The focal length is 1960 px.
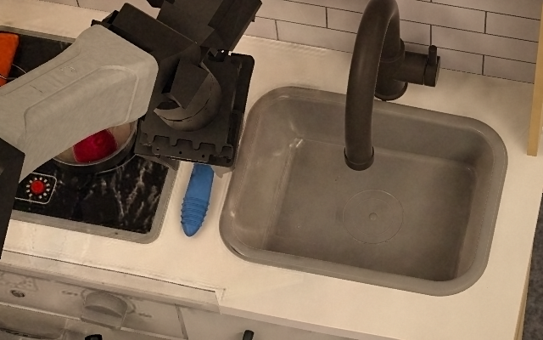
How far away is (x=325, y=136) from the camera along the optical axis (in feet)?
6.173

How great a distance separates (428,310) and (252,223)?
0.637ft

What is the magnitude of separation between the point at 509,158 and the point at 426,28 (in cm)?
14.1

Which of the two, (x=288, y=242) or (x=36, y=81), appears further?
(x=288, y=242)

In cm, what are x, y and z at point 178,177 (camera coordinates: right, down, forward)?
(-8.6, 0.7, 180.8)

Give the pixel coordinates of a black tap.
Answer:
(433, 62)

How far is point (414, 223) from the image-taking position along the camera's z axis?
184.1 cm

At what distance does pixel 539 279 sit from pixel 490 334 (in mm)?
733

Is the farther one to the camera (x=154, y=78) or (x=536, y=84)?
(x=536, y=84)

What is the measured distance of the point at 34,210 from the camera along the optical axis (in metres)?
1.797

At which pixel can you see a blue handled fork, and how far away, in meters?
(198, 190), 1.781 meters

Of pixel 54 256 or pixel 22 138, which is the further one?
pixel 54 256

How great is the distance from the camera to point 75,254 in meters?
1.778

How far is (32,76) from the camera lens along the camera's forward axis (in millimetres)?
1411

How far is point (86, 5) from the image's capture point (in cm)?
189.7

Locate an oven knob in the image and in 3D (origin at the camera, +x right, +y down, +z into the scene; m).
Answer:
(112, 308), at (-0.146, 0.127, 1.801)

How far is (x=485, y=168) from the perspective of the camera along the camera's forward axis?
1.823 m

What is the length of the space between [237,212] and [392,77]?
18.7cm

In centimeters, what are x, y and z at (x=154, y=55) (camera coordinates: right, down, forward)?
(-8.8, -8.6, 147.2)

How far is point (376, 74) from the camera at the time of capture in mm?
1644
